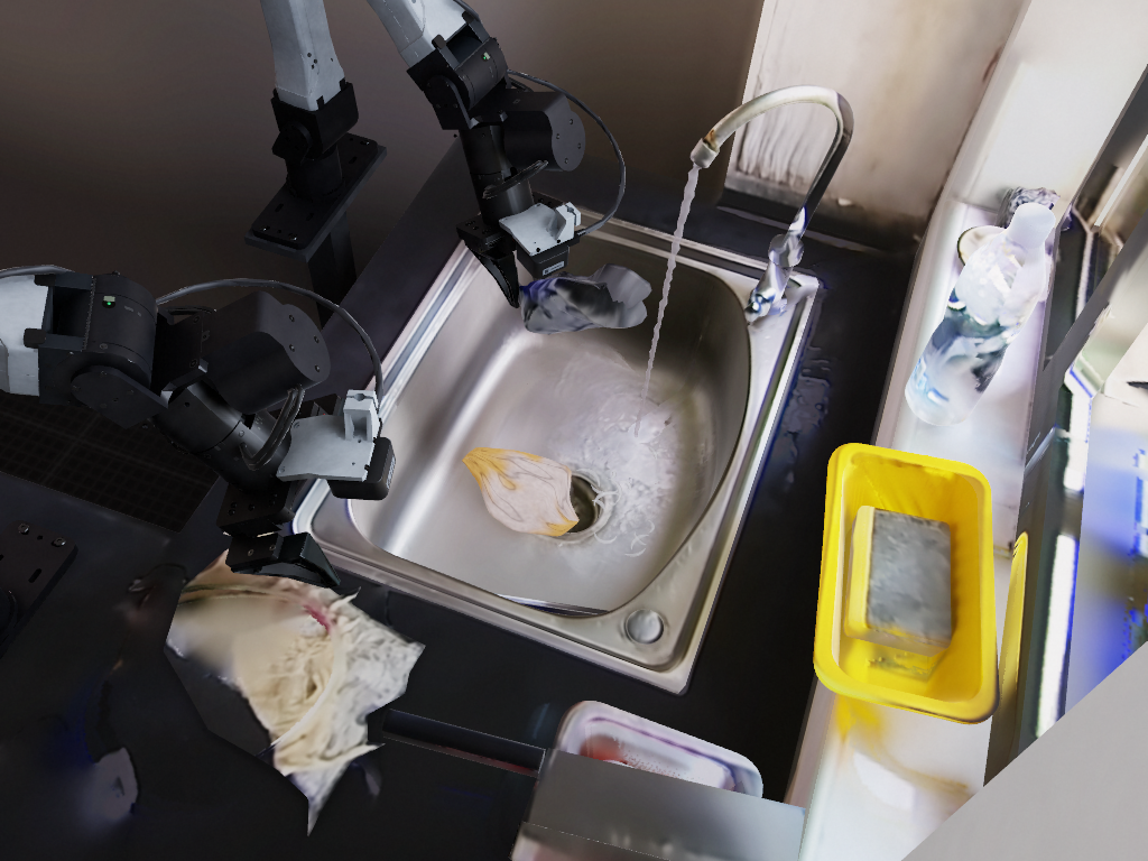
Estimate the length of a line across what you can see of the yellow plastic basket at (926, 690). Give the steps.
Physical size ≈ 12.9 cm
Edge pixels: (820, 576), (994, 590)
Size in the image = sqrt((994 - 820)^2 + (590 - 576)^2) = 175 px
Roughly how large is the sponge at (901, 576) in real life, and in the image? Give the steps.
Physical size ≈ 11.2 cm
Edge pixels: (895, 647), (908, 514)
Size in the image = sqrt((908 - 895)^2 + (647 - 514)^2) = 134 px
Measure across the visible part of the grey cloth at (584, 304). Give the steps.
Physical size ≈ 5.7 cm
Edge pixels: (582, 275), (587, 328)
Size in the image = sqrt((587 - 582)^2 + (328 - 275)^2) = 53 px
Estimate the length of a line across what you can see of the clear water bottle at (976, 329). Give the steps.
Physical size ≈ 5.8 cm
Edge pixels: (945, 313), (1008, 346)
Size in the image = sqrt((1008 - 945)^2 + (346 - 313)^2) = 71 px
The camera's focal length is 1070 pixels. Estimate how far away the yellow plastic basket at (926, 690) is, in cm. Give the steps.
Depth = focal length * physical size / size in the image = 1070 * 12.9 / 175 = 78.9 cm
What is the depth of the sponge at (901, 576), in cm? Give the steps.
Depth = focal length * physical size / size in the image = 1070 * 11.2 / 134 = 89.4 cm
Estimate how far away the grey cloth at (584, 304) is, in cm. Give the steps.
Depth = focal length * physical size / size in the image = 1070 * 5.7 / 53 = 115.1 cm
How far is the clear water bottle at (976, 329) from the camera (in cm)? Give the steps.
Depth = focal length * physical size / size in the image = 1070 * 5.8 / 71 = 87.4 cm
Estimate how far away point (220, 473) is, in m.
0.764
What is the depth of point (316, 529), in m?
1.032
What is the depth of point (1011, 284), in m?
0.819
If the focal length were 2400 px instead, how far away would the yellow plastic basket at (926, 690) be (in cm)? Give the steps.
Depth = focal length * physical size / size in the image = 2400 * 12.9 / 175 = 176.9 cm
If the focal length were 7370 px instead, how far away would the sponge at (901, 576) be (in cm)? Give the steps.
Depth = focal length * physical size / size in the image = 7370 * 11.2 / 134 = 616.0 cm
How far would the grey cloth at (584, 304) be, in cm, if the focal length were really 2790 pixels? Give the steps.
Depth = focal length * physical size / size in the image = 2790 * 5.7 / 53 = 300.1 cm
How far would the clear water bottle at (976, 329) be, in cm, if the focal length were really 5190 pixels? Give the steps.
Depth = focal length * physical size / size in the image = 5190 * 5.8 / 71 = 424.0 cm
